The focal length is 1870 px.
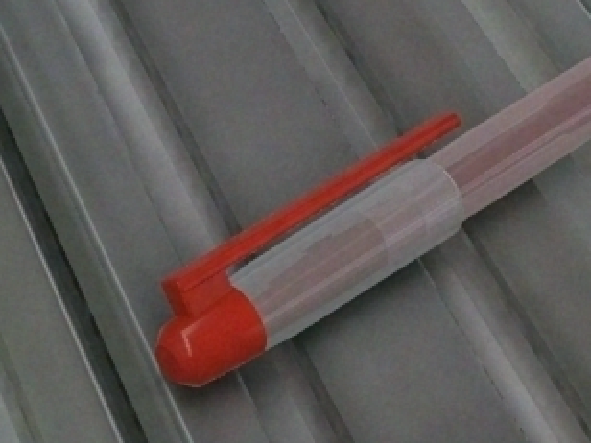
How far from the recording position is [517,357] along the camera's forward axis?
24.6cm

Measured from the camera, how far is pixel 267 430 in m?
0.234

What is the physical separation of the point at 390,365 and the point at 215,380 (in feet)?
0.072

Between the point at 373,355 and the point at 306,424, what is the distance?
1.2cm

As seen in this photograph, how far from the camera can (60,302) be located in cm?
25.6

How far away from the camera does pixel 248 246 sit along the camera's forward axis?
224 mm

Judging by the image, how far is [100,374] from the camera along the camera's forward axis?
0.250 meters

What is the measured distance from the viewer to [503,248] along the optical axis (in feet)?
0.816

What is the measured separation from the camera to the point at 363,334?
235 mm

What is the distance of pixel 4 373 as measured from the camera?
256mm

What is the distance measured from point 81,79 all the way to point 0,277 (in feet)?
0.096

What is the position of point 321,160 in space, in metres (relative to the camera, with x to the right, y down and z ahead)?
(0.004, -0.008, 0.256)

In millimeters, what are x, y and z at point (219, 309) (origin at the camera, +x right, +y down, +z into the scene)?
(-9, 10, 221)

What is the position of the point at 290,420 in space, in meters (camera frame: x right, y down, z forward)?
(-0.001, 0.025, 0.236)

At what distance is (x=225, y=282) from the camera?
8.77 inches
